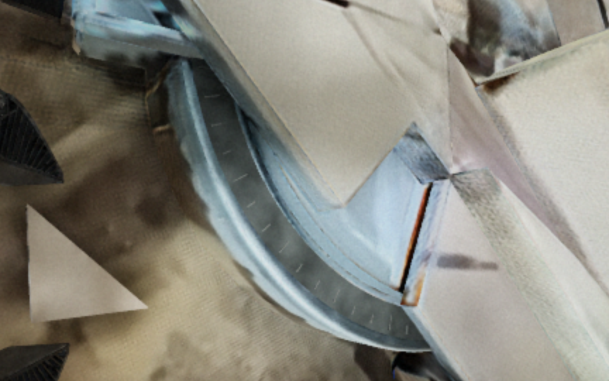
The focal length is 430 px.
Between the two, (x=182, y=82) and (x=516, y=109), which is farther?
(x=516, y=109)

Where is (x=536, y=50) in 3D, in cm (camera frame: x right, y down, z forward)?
(15.3, -9.5, 34.3)

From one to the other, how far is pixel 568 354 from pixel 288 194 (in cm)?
19.2

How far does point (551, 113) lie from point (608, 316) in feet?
0.381

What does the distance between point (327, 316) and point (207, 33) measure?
0.473ft

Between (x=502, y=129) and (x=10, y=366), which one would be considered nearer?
(x=10, y=366)

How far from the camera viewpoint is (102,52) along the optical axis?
18.3 centimetres

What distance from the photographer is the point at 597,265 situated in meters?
0.293

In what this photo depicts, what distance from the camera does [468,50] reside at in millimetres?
297

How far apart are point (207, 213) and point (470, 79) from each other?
0.161 meters

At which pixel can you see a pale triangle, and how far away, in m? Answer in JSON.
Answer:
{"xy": [55, 287], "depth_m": 0.162}

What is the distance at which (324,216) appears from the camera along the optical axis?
0.690 ft

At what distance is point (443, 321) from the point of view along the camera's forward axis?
222 millimetres

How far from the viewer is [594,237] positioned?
28.2 cm

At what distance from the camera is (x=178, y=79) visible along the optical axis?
0.191 m

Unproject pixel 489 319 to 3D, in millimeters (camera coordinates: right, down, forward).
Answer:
(93, 69, 244)

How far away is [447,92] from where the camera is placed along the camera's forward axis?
244 mm

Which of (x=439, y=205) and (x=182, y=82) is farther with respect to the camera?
(x=439, y=205)
